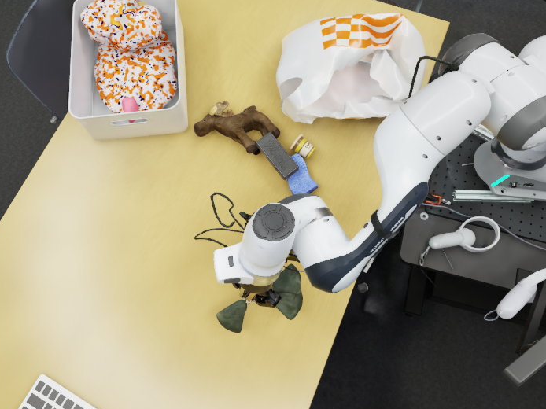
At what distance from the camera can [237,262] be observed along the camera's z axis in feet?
3.167

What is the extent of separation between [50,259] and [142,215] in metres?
0.261

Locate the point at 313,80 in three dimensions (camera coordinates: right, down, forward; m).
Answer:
(0.101, -0.312, 1.286)

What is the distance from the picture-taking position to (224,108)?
137.4cm

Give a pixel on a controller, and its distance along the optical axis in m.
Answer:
(459, 239), 1.381 m

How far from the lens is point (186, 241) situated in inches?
52.11

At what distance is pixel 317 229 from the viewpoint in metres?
0.902

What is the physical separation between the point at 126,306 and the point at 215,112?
1.832ft

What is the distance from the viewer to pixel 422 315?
2.263 metres

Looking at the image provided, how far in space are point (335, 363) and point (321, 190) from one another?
3.584 feet

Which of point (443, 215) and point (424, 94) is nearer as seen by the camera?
point (424, 94)

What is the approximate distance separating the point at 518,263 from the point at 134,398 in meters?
1.023

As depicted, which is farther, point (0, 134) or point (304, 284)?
point (0, 134)

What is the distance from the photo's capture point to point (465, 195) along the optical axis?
1.423m

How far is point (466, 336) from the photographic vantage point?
2240 mm

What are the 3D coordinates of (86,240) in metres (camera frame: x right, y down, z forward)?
(-0.491, 0.094, 1.323)

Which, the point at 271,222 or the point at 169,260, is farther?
the point at 169,260

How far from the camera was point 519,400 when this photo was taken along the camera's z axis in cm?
216.9

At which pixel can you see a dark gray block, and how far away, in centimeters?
(271, 146), 134.9 centimeters

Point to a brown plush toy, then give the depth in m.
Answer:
(261,123), 1.382 m
